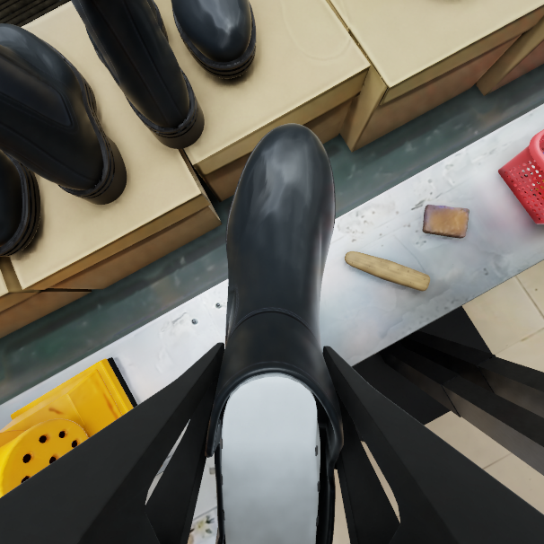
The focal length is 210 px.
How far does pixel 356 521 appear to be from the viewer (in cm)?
6.8

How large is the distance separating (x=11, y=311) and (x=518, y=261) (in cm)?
80.2

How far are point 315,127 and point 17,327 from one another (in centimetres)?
61.5

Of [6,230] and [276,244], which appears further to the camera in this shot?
[6,230]

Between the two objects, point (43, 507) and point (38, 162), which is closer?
point (43, 507)

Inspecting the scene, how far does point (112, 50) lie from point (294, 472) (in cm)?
29.2

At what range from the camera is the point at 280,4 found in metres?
0.27

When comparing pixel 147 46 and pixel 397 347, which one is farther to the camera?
pixel 397 347

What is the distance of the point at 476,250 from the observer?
1.181ft

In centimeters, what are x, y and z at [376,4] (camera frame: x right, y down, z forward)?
(13.3, -34.3, 26.7)

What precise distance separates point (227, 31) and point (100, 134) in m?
0.18

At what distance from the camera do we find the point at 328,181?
16.3cm

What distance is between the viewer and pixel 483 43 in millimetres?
272

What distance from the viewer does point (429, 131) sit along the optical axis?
385 millimetres

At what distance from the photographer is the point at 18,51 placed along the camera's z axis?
0.21 metres

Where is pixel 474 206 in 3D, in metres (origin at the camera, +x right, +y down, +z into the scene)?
(0.341, -0.113, 0.362)

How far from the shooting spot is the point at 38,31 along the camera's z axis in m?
0.29
